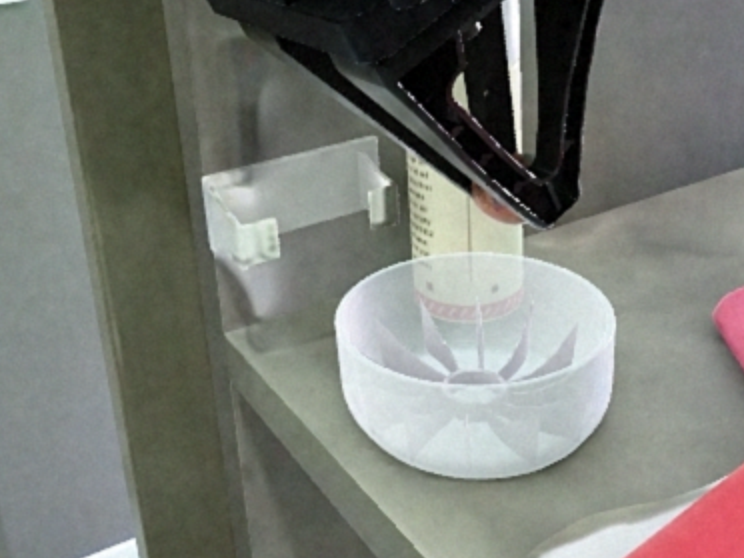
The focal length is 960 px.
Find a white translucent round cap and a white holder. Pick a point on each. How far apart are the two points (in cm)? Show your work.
White translucent round cap: at (531, 341), depth ≈ 27.4 cm
White holder: at (243, 213), depth ≈ 29.3 cm
Gap in the image plane ≈ 9.0 cm
Depth gap = 29.3 − 27.4 = 1.9 cm
Straight-line distance = √(gap in the image plane² + depth gap²) = √(9.0² + 1.9²) = 9.2 cm
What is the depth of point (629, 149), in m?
0.366
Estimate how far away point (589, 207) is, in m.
0.364
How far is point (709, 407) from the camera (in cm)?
24.8
